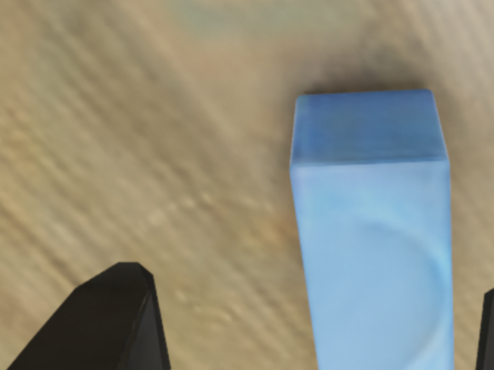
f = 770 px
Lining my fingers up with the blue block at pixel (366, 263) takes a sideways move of 0.3in right.
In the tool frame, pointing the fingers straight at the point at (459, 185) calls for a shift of 1.2in right and 0.4in down.
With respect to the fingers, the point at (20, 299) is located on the left.
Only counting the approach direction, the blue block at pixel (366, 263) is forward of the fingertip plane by 0.9in.
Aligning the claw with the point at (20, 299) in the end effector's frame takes 3.0in left and 1.8in down.
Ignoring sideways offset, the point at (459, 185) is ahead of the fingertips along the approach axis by 2.1in.
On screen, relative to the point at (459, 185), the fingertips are lower.
